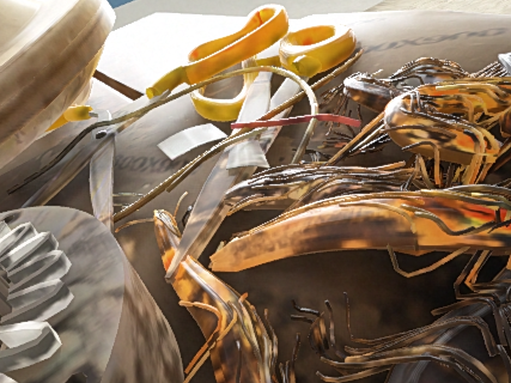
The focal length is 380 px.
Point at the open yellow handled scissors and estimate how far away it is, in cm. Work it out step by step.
Location: (244, 46)
Edge pixels: (147, 95), (287, 14)
Size in the image = sqrt((287 - 147)**2 + (95 - 14)**2) = 162 px
True size ~ 9.2 cm
Distance from the camera = focal length * true size / size in the image = 380 * 9.2 / 162 = 21.6 cm
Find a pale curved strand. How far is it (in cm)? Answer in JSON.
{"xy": [260, 68], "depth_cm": 18.4}
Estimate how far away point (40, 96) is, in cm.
16.3
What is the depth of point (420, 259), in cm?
9.2
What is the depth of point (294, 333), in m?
0.086
